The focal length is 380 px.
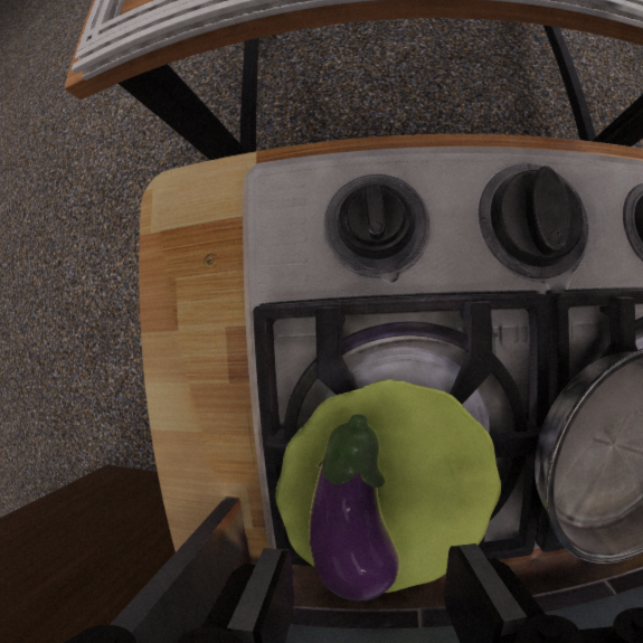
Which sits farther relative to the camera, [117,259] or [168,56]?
[117,259]

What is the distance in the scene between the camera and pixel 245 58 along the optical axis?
0.596m

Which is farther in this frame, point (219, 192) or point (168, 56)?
point (168, 56)

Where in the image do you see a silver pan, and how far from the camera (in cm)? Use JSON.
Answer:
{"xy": [613, 441], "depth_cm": 13.7}

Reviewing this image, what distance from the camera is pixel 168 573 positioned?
0.128 m

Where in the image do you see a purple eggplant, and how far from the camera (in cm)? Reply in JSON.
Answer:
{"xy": [366, 569], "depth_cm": 11.9}

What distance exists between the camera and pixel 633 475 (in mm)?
134

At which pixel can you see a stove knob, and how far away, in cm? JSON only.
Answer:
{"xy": [538, 217], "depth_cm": 14.2}

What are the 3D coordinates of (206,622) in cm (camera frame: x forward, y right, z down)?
(6.0, -2.5, 6.1)

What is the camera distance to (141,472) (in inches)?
31.12

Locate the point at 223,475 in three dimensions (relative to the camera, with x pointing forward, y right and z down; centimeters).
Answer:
(20.4, -5.8, 8.8)

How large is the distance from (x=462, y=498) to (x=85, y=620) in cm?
45.4

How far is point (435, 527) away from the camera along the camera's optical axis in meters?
0.147

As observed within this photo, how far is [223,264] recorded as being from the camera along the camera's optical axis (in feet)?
0.665

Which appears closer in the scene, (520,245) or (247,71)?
(520,245)

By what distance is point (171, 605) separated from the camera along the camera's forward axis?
0.116 metres

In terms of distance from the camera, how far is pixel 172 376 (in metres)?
0.209

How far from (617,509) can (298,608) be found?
0.195 m

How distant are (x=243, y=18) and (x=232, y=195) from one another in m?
0.134

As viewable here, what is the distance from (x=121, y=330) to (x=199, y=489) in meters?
0.731
